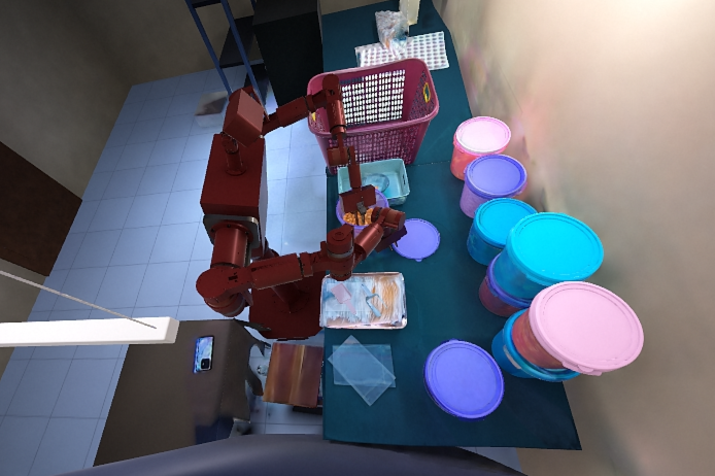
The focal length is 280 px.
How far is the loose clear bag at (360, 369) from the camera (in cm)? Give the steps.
Physical size ≈ 22.3 cm
Opposite edges: (338, 348), (383, 392)
Size in the image = sqrt((383 - 338)^2 + (392 - 348)^2) = 63 px
Distance from the camera = focal length * physical size / size in the image = 280 * 22.3 / 63 = 99.1 cm
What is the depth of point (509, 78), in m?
1.25
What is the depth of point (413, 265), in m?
1.19
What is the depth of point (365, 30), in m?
1.98
